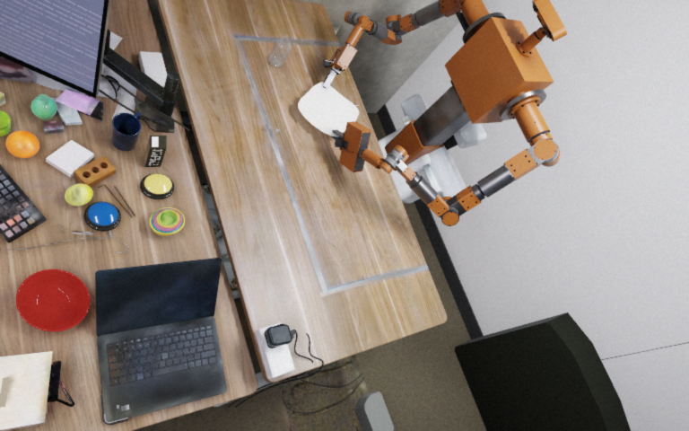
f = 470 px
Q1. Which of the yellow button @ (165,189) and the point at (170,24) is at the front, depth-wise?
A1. The yellow button @ (165,189).

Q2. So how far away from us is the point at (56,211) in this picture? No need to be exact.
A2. 1.3 metres.

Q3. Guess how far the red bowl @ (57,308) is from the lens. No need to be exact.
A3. 1.2 metres.

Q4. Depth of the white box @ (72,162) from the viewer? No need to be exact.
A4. 1.4 metres.

